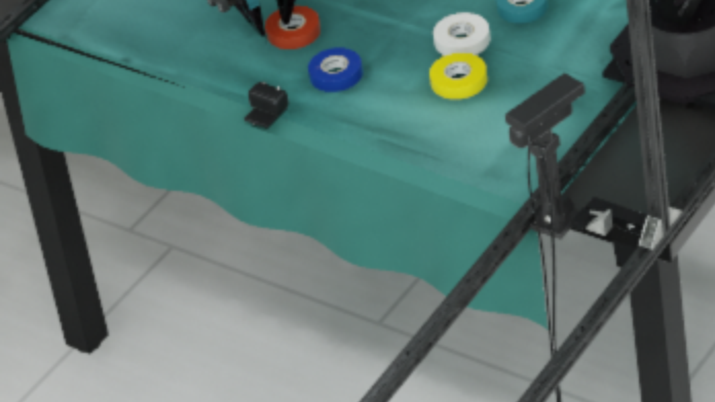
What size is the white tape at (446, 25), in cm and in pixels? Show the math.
Real size ≈ 7.5 cm
Edges: (434, 33), (488, 33)
Apparent size = 488 - 434 = 54 px
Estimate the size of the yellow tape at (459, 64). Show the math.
Real size ≈ 7.7 cm
Edges: (429, 75), (486, 75)
Apparent size = 486 - 429 = 57 px
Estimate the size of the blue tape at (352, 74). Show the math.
Real size ≈ 7.6 cm
Edges: (308, 69), (363, 69)
Apparent size = 363 - 308 = 55 px
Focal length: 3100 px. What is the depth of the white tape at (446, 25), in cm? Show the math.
Distance = focal length × real size / apparent size = 3100 × 7.5 / 54 = 430.6 cm
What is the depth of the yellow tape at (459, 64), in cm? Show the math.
Distance = focal length × real size / apparent size = 3100 × 7.7 / 57 = 418.8 cm
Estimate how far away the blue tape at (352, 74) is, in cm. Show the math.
Distance = focal length × real size / apparent size = 3100 × 7.6 / 55 = 428.4 cm
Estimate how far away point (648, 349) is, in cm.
409.1
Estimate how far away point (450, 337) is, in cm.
483.4
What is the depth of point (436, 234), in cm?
405.0
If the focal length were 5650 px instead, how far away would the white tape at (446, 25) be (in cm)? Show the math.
Distance = focal length × real size / apparent size = 5650 × 7.5 / 54 = 784.7 cm
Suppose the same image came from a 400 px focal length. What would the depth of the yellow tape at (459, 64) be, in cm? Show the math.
Distance = focal length × real size / apparent size = 400 × 7.7 / 57 = 54.0 cm
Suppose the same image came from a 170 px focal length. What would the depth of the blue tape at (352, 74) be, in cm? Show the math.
Distance = focal length × real size / apparent size = 170 × 7.6 / 55 = 23.5 cm
